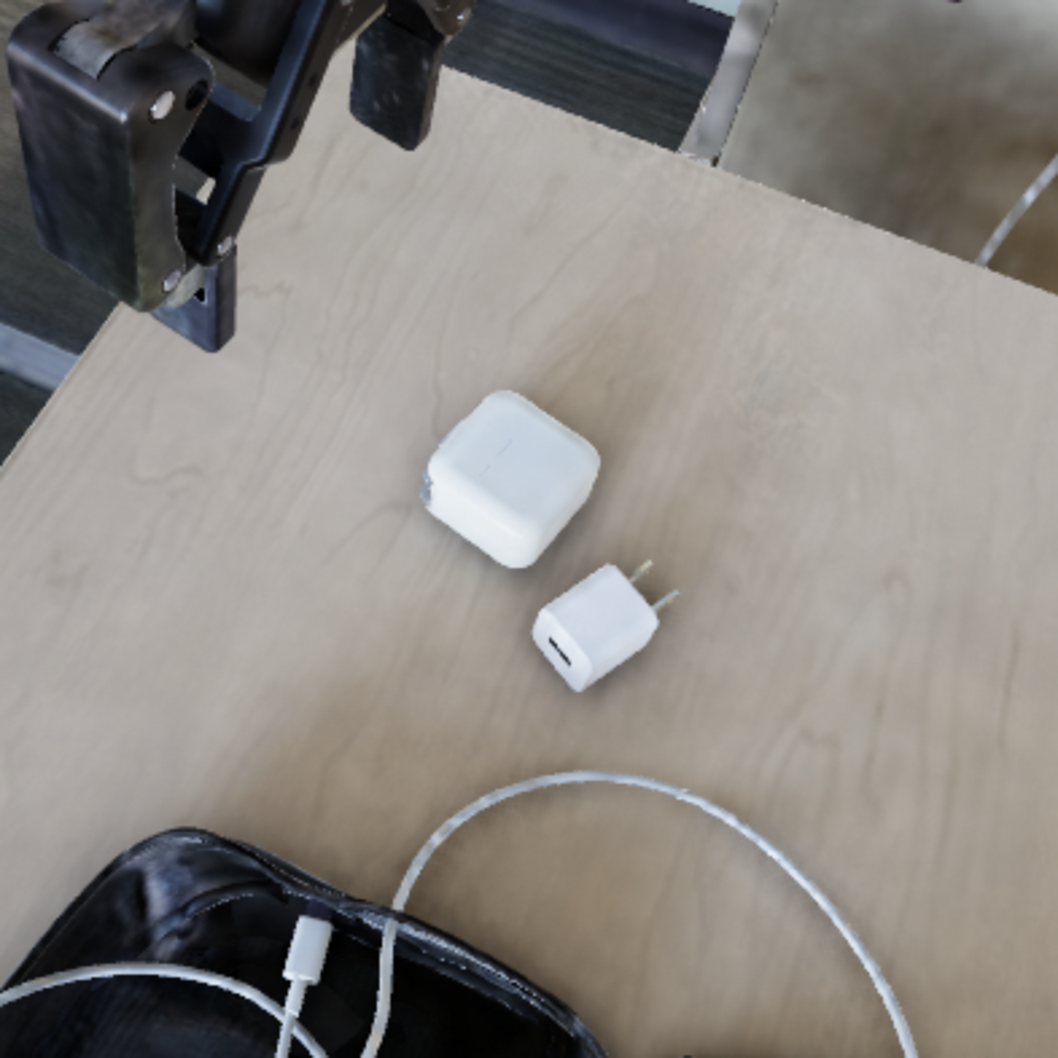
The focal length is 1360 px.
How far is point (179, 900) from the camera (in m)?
0.384
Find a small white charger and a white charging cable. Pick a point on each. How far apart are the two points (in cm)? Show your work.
Small white charger: pixel (623, 623), depth: about 41.6 cm
White charging cable: pixel (308, 946), depth: about 36.9 cm
Gap in the image plane: about 12.4 cm
Depth gap = 41.6 - 36.9 = 4.7 cm
Distance = sqrt(gap in the image plane^2 + depth gap^2) = sqrt(12.4^2 + 4.7^2) = 13.3 cm
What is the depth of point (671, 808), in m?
0.414
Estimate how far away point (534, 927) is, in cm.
39.5
